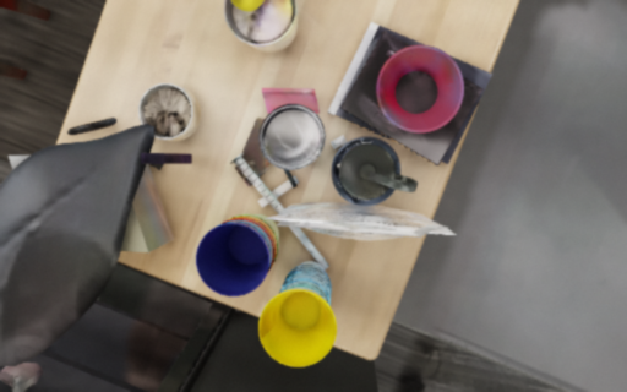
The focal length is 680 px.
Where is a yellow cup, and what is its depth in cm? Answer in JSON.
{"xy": [298, 333], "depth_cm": 82.3}
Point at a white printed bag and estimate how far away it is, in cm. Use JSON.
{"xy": [350, 221], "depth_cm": 81.3}
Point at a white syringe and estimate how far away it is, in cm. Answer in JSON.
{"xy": [265, 192], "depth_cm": 103.6}
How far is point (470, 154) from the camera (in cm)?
205.4
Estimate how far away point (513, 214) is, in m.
2.063
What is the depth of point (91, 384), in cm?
133.2
